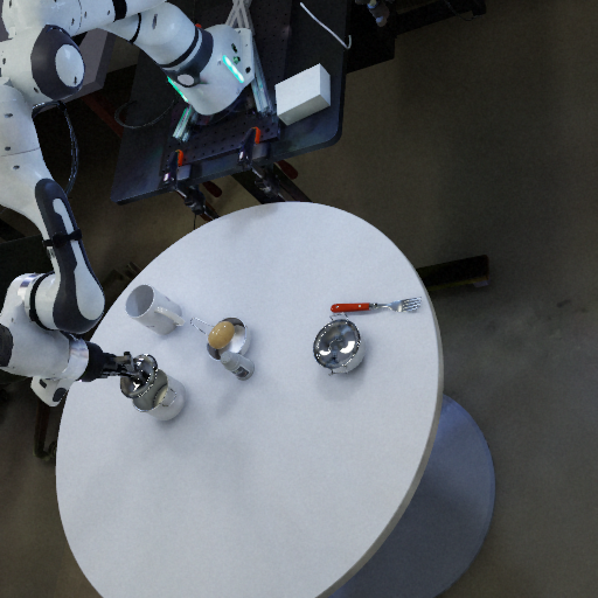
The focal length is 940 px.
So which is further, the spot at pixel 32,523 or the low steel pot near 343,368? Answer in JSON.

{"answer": "spot at pixel 32,523"}

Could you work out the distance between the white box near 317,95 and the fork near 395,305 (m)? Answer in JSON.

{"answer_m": 0.47}

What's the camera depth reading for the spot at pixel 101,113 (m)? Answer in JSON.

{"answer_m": 2.75}

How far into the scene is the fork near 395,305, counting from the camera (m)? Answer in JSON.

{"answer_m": 1.77}

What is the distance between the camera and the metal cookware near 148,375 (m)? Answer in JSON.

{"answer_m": 1.84}

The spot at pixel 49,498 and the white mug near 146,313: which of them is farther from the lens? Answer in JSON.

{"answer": "spot at pixel 49,498"}

